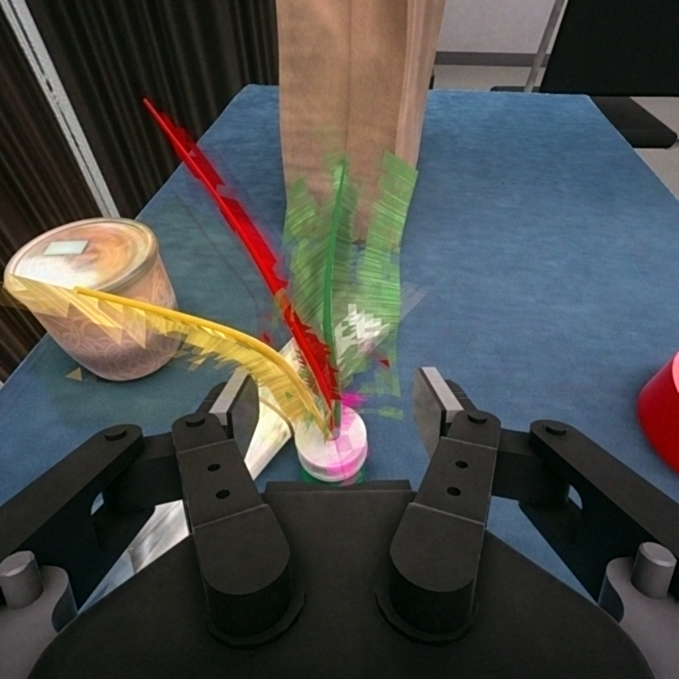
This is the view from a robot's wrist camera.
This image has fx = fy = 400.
Question: What's the camera's distance to point (635,550)? In meters, please. Round it. Digits only.
Answer: 0.07

Question: Let me know the depth of the colourful toy at (218,256). In meters, please. Round it. Digits only.
Answer: 0.09

Question: Determine the additional camera distance of point (602,134) over point (426,380). In meters, please. Round it. Digits only.
Answer: 0.43

Question: quick check: point (648,407) or point (300,507) closer to cam?
Answer: point (300,507)

Question: Looking at this photo, would you say point (440,649) is nearer to the camera than point (618,325)? (Y/N)
Answer: Y

